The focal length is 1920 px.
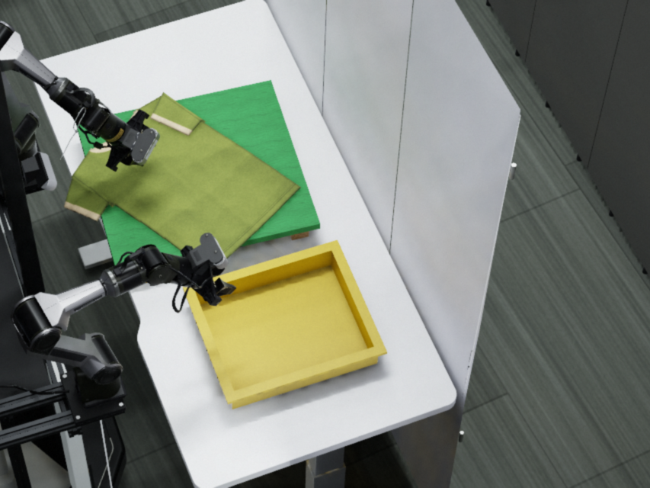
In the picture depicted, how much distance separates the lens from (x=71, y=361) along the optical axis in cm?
388.7

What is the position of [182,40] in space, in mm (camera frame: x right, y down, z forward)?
(-344, -492, 4646)

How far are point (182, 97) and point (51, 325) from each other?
1006 millimetres

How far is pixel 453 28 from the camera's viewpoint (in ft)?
11.24

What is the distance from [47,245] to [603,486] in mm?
1613

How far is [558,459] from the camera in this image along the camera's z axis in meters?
4.89

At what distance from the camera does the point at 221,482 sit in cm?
401.9

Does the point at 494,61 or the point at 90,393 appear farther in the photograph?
the point at 494,61

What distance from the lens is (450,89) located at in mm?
3551

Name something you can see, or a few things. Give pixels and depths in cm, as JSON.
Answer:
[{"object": "board", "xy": [257, 129], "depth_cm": 441.5}, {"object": "open container", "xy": [286, 299], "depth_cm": 425.6}]

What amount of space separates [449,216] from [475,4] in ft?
6.53

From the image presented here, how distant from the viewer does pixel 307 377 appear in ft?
13.39

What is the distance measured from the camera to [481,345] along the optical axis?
16.623 ft

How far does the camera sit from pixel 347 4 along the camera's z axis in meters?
4.02

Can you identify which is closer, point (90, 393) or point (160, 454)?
point (90, 393)

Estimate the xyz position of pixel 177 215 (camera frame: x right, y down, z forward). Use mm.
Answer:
(-327, -63, 4278)

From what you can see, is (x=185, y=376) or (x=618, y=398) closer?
(x=185, y=376)

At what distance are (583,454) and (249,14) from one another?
55.03 inches
